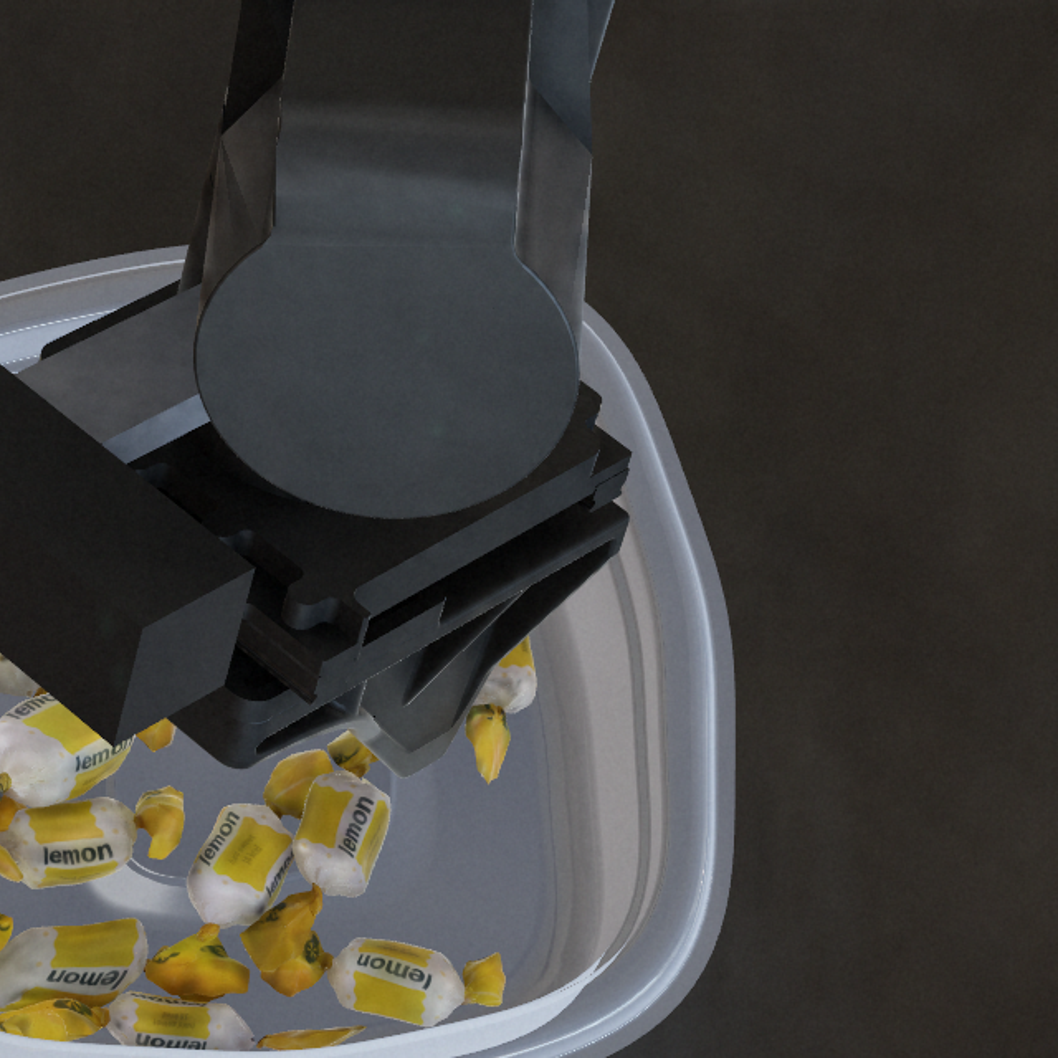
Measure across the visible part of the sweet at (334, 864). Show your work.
True size ≈ 1.7 cm
Opposite edges: (292, 845), (368, 880)
Size in pixels = √((368 − 292)² + (880 − 845)²) = 84 px
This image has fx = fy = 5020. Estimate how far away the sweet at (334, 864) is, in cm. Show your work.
Depth = focal length × true size ÷ size in pixels = 5020 × 1.7 ÷ 84 = 101.6 cm
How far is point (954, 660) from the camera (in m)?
0.98
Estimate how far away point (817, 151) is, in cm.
103.3
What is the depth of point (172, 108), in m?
1.04
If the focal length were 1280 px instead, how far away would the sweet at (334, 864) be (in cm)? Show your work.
Depth = focal length × true size ÷ size in pixels = 1280 × 1.7 ÷ 84 = 25.9 cm
